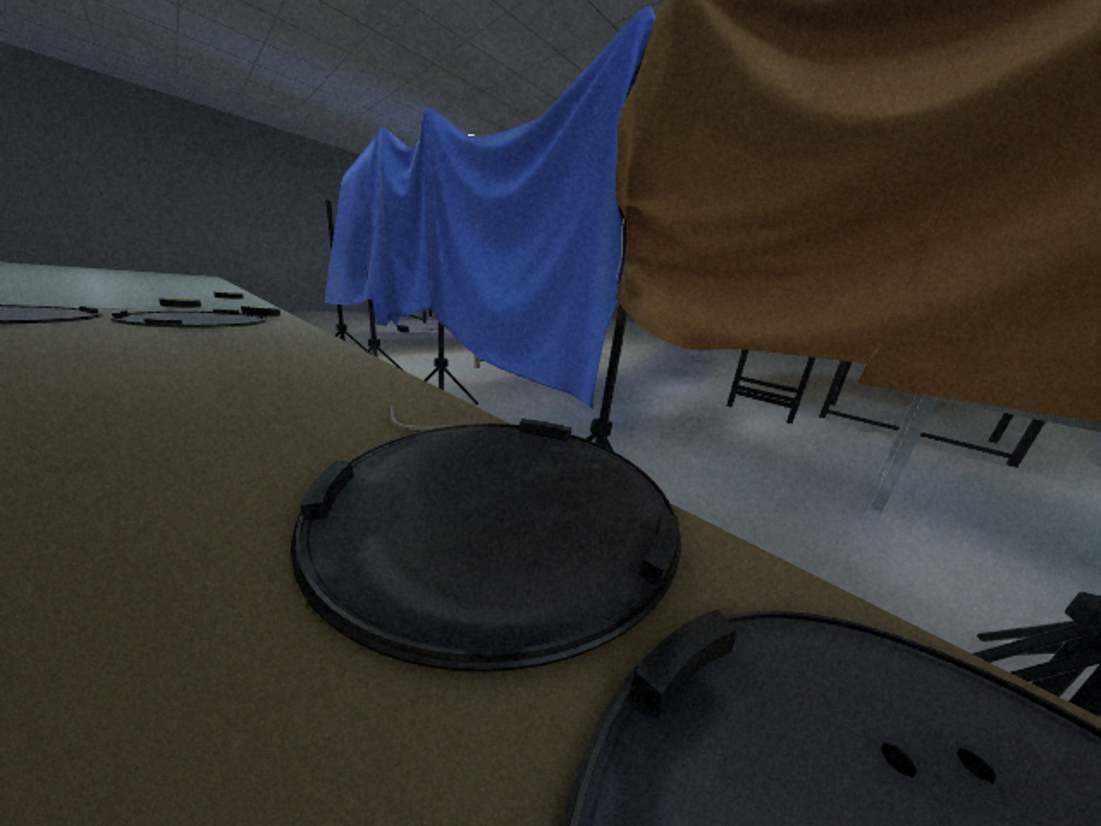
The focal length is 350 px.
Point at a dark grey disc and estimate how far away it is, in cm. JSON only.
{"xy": [597, 537], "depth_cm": 17.8}
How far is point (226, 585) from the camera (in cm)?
13.5
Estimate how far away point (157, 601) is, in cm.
12.6
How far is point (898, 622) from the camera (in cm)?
14.9
